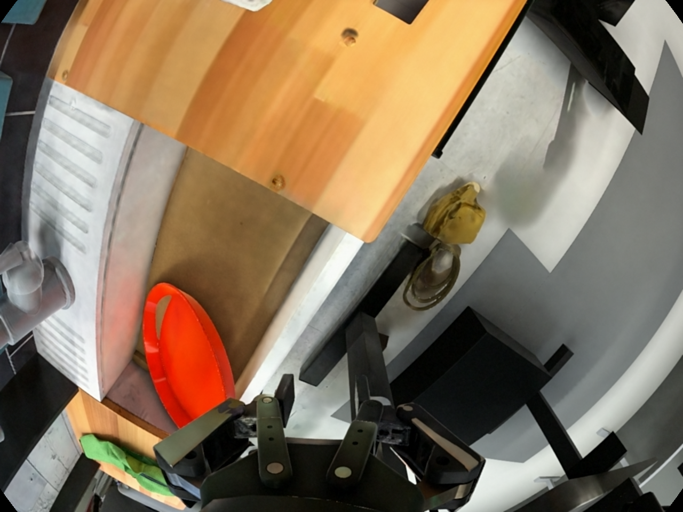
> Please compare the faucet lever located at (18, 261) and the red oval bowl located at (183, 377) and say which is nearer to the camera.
the faucet lever
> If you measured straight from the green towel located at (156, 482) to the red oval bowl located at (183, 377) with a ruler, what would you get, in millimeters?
~197 millimetres
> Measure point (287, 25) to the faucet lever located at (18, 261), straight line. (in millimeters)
~221 millimetres
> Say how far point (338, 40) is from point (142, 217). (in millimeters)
~205 millimetres
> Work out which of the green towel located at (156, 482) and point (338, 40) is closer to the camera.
point (338, 40)
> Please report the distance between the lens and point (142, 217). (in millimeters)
~202 millimetres
